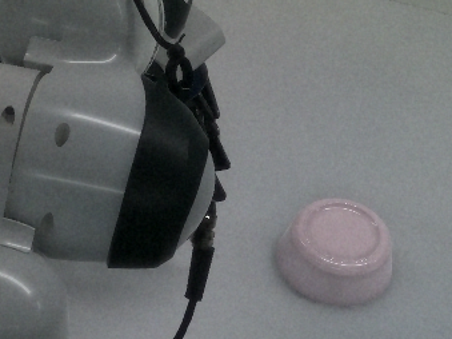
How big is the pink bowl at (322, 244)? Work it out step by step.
Physical span ≈ 11.6 cm
Edge pixels: (277, 252), (391, 252)
Span in pixels = 391 - 277 = 114 px
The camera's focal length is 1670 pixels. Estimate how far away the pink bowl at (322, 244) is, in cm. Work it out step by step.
Distance = focal length * physical span / span in pixels = 1670 * 11.6 / 114 = 169.9 cm
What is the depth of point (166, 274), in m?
1.67
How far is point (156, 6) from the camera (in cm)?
110.8
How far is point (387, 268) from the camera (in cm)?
168.0
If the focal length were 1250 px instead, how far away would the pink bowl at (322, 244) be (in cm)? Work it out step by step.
Distance = focal length * physical span / span in pixels = 1250 * 11.6 / 114 = 127.2 cm
